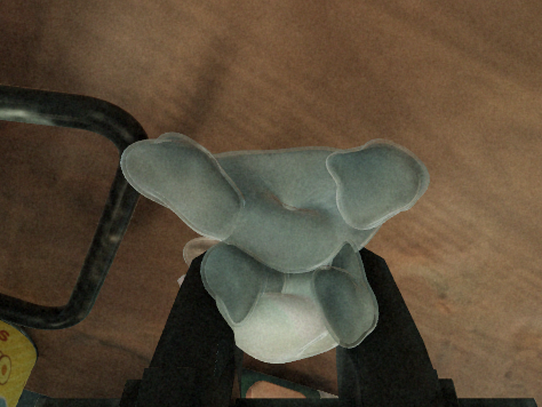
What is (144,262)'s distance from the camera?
217mm

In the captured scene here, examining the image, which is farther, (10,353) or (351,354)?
(10,353)

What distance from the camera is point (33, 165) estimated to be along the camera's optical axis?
18.5 centimetres

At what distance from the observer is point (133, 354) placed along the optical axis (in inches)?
10.47

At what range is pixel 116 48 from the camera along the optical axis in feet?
0.503

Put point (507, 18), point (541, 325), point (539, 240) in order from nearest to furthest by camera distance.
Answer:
point (507, 18) → point (539, 240) → point (541, 325)

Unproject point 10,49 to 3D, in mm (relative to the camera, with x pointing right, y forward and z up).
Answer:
(-79, 156, 47)

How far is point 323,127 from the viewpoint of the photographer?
168mm

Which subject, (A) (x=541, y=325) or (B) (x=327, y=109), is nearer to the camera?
(B) (x=327, y=109)

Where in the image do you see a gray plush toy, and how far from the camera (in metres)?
(278, 223), 0.100 metres

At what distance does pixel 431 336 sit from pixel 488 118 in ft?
0.410

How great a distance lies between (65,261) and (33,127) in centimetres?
6.8

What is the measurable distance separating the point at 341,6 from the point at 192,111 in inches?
2.29

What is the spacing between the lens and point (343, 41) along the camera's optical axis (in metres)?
0.148

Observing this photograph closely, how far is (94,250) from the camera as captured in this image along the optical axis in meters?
0.150

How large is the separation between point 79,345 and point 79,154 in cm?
12.6

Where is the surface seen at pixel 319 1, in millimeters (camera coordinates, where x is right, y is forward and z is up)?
(14, 141, 57)

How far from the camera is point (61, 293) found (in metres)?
0.234
